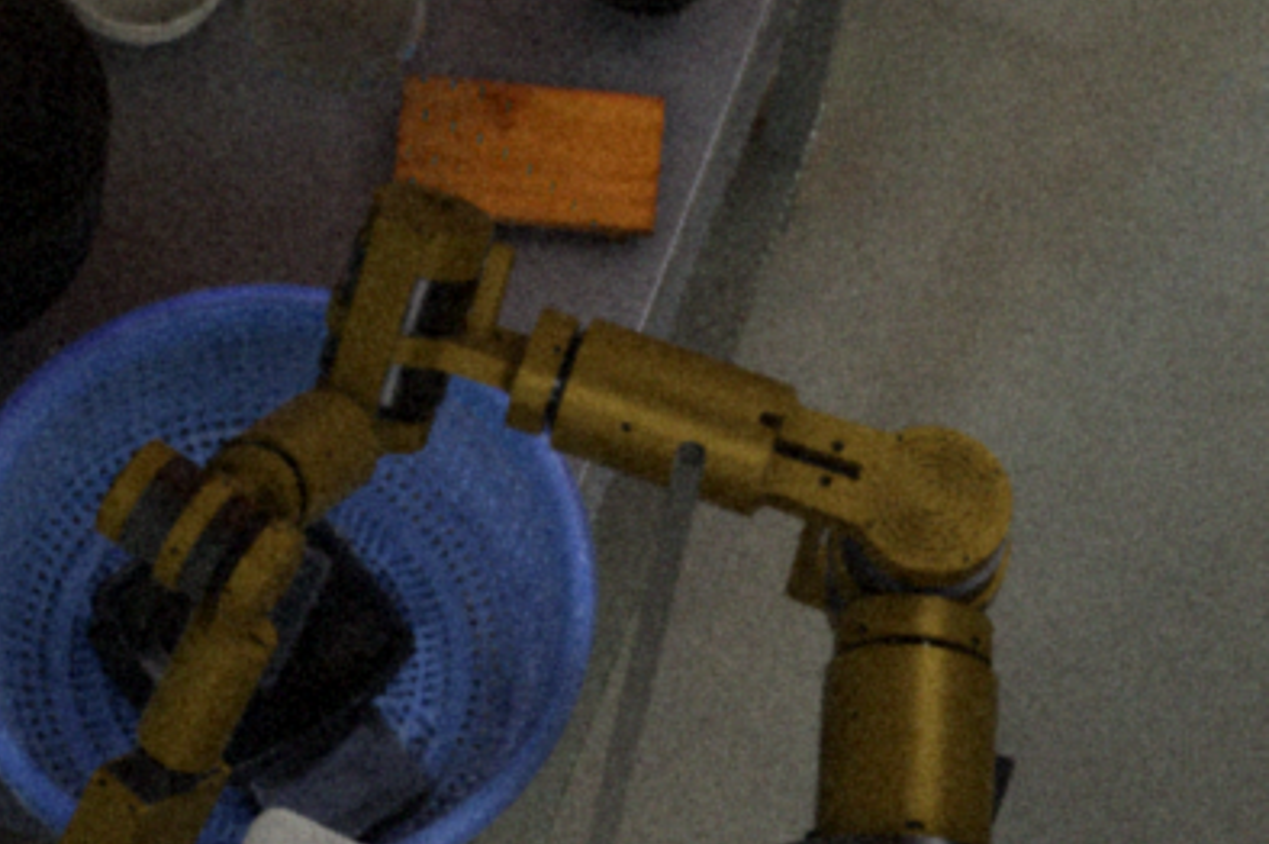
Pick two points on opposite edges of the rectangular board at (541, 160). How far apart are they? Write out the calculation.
Actual size ≈ 16.9 cm
Opposite edges: (396, 146), (659, 172)
Size in pixels = √((659 - 396)² + (172 - 146)²) = 264 px
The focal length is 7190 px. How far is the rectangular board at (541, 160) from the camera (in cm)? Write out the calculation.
Distance = focal length · actual size / size in pixels = 7190 · 16.9 / 264 = 460.3 cm
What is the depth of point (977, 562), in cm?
415.6
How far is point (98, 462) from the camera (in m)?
4.521
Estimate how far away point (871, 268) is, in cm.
591.4
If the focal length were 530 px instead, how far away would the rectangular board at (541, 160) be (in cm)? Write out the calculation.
Distance = focal length · actual size / size in pixels = 530 · 16.9 / 264 = 33.9 cm
